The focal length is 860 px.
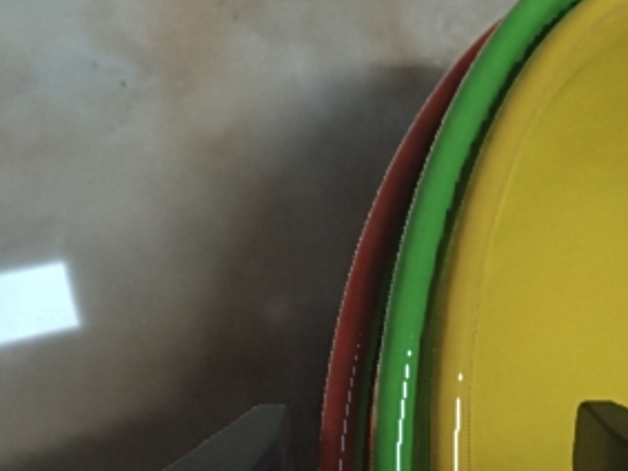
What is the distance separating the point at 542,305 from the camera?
15.3 centimetres

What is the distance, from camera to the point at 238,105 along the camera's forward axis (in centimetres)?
16.3

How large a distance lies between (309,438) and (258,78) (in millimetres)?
68

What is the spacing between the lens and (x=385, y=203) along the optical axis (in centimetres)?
10.5

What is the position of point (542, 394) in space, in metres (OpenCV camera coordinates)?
(0.041, 0.028, 0.150)

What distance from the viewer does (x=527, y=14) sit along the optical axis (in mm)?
108

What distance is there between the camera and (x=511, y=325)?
0.485ft

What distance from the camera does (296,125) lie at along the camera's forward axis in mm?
170

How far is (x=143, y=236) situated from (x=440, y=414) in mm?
78

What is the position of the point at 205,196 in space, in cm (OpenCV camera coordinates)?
(-1.9, -0.6, 15.6)

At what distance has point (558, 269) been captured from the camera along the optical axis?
15.7 cm

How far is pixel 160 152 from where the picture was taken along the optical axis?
153 mm

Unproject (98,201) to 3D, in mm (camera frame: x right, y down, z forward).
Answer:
(-35, -5, 145)

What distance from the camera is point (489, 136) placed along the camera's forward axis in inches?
3.84
